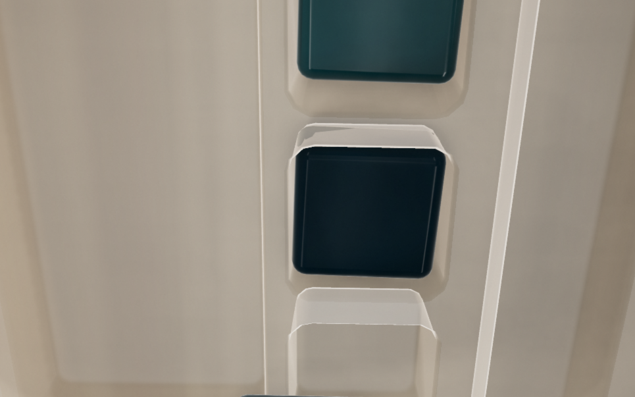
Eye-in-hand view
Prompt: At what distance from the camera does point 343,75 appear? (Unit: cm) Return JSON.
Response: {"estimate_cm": 9.5}

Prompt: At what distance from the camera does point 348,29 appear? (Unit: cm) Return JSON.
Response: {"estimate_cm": 9.3}

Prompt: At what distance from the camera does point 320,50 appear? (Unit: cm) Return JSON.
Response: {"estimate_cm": 9.4}

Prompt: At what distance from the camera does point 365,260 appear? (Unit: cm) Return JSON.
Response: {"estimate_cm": 10.7}

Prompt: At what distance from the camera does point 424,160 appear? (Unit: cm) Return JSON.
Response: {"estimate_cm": 10.0}

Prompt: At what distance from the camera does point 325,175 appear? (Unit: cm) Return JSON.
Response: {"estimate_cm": 10.1}

